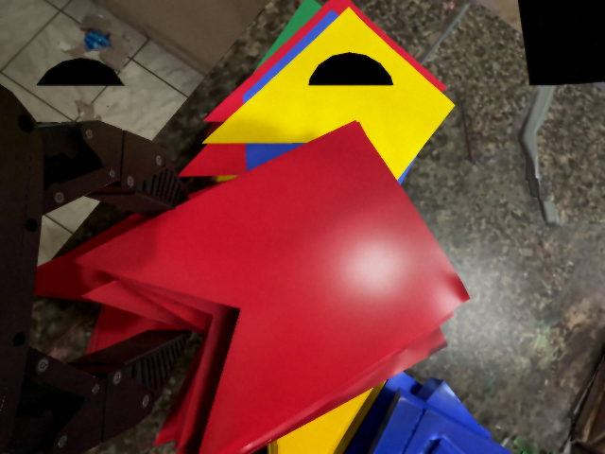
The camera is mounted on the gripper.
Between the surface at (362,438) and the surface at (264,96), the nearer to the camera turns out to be the surface at (264,96).
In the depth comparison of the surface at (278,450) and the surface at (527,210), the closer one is the surface at (278,450).
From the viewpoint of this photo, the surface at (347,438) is 31.2 cm away.
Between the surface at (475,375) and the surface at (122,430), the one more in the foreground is the surface at (122,430).
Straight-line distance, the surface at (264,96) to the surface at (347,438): 34.0 cm.
